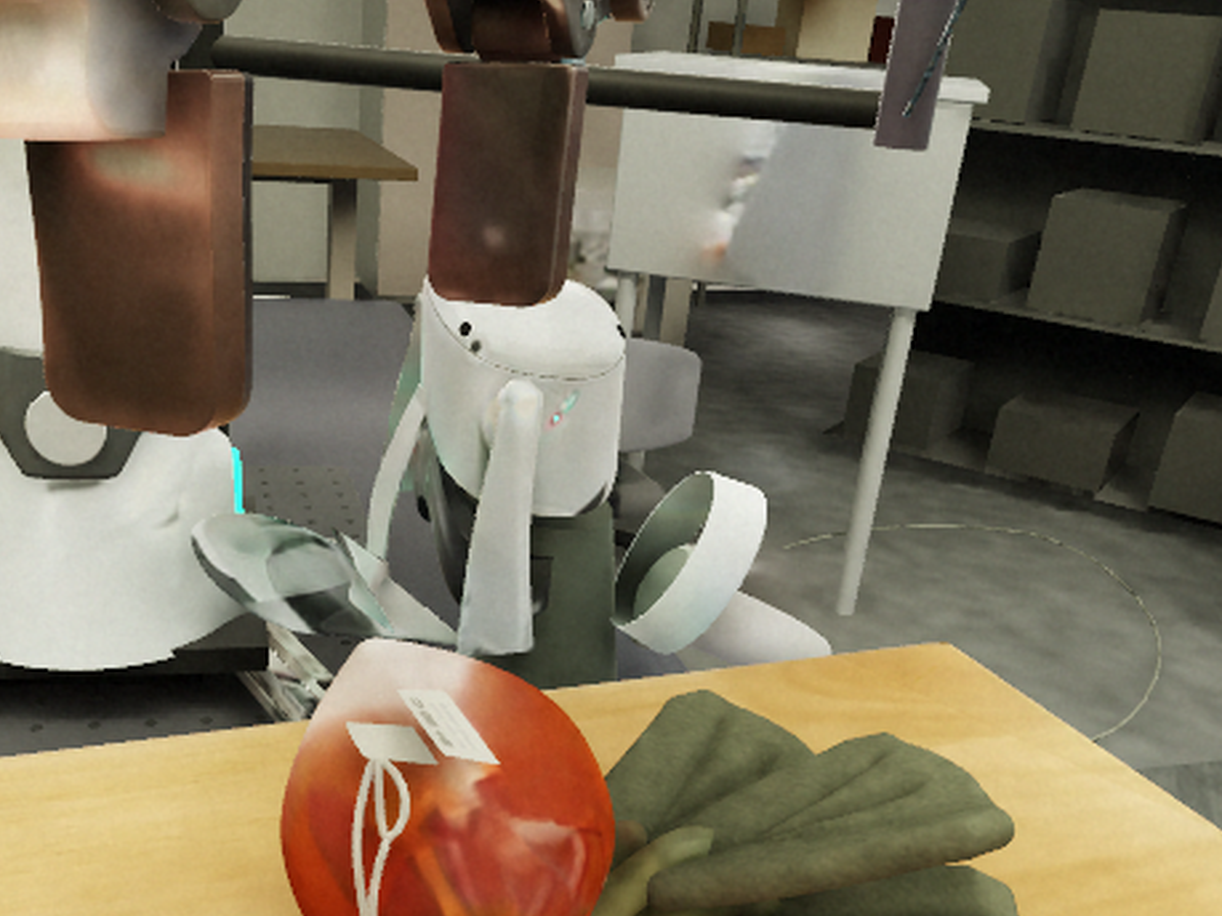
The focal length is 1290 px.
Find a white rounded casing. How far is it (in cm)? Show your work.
Position in the image: (531, 446)
Endpoints: (319, 634), (614, 315)
Apparent size = sqrt((614 - 319)^2 + (634 - 315)^2) = 434 px
Actual size: about 18.6 cm
Depth = focal length * actual size / apparent size = 1290 * 18.6 / 434 = 55.3 cm
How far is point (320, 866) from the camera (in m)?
0.276
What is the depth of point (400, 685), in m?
0.287
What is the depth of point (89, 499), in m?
0.568
